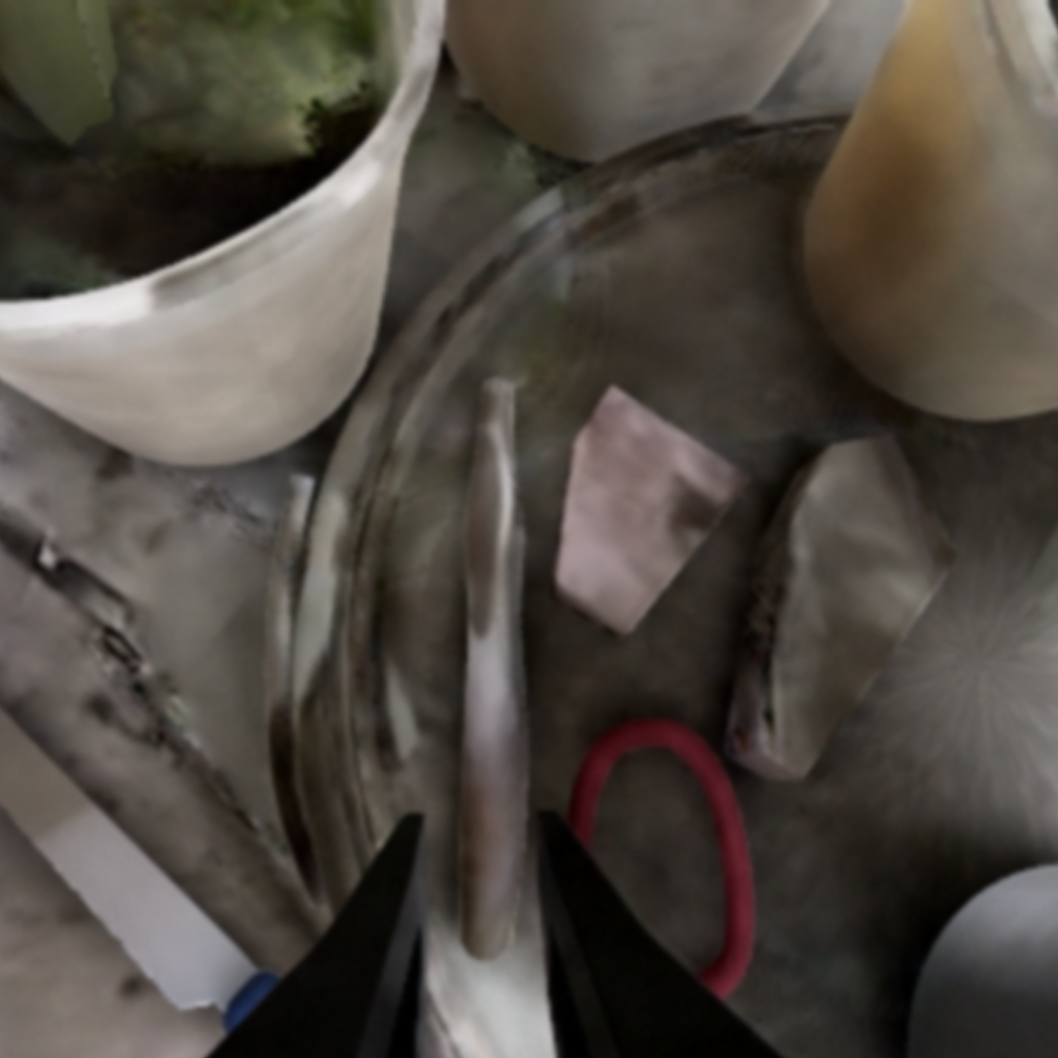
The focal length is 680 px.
**In this picture, how far from the camera is the angular chip at (845, 512) in inches?**
5.3 inches

**What's the camera's distance to the white pot at (68, 102) in inches?**
4.6 inches

**I need the actual distance from the long narrow strip at (493, 518) to the blue handled knife at (172, 921), not the on-screen one. (in inches)**
4.0 inches

